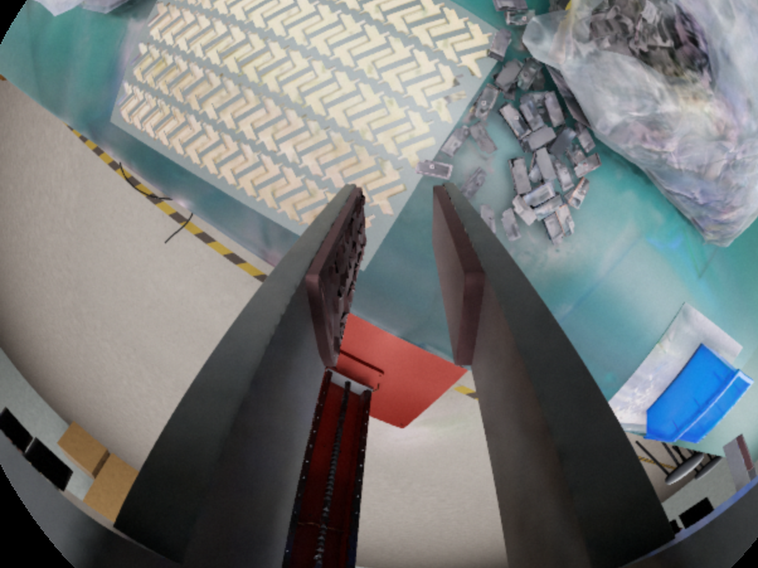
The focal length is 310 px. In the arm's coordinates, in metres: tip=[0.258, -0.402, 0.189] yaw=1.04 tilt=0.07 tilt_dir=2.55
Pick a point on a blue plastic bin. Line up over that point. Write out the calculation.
Blue plastic bin: at (712, 399)
Spot straight below the gripper: (401, 175)
Gap right in the image ≈ 0.328 m
Gap up in the image ≈ -0.198 m
Image right, in the arm's axes = (cos(yaw), sin(yaw)) = (cos(1.04), sin(1.04)) = (0.506, 0.862)
Image up, in the arm's axes = (-sin(yaw), cos(yaw)) = (-0.862, 0.506)
Move = gap right × image right + gap up × image up = 0.328 × (0.506, 0.862) + (-0.198) × (-0.862, 0.506) = (0.337, 0.183) m
Target = tip + move = (0.258, -0.402) + (0.337, 0.183) = (0.595, -0.219) m
Distance to move = √(0.337² + 0.183²) = 0.383 m
Lined up before the move (within 0.02 m)? 0.383 ≥ 0.02, so no
